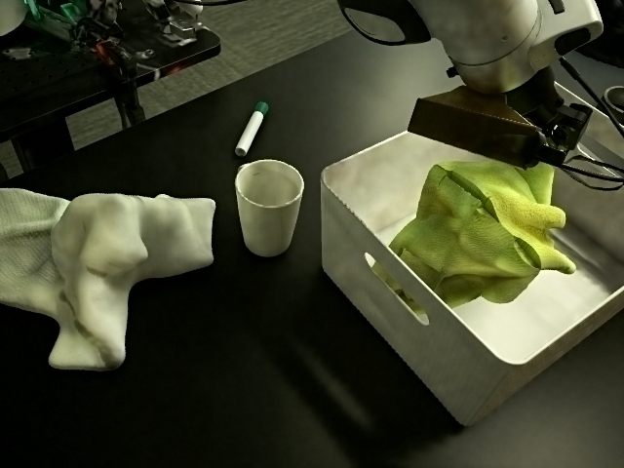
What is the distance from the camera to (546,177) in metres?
0.69

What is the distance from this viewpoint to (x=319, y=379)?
2.196ft

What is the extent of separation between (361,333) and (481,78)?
323mm

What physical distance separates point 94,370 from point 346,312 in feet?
0.97

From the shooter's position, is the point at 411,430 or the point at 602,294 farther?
the point at 602,294

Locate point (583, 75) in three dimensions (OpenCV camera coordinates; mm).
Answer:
(511, -298, 1123)

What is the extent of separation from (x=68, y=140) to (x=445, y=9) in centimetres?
71.2

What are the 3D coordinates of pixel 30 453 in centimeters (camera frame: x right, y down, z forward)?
(-27.8, 21.8, 59.0)

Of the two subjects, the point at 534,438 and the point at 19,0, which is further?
the point at 19,0

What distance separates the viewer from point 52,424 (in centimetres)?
61.1

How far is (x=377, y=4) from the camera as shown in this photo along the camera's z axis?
0.52 m

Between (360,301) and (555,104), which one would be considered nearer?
(555,104)

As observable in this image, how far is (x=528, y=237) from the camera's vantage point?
0.61m

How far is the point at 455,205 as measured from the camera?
0.64 metres

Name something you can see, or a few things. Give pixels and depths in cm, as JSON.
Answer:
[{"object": "white towel", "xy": [89, 260], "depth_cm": 64.5}, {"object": "white mug", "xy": [270, 187], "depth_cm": 76.5}, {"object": "green-capped white marker", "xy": [247, 133], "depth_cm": 90.4}]

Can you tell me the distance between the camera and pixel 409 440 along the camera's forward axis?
0.63 meters

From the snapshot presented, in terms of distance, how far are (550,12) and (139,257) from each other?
480 mm

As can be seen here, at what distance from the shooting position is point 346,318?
28.56 inches
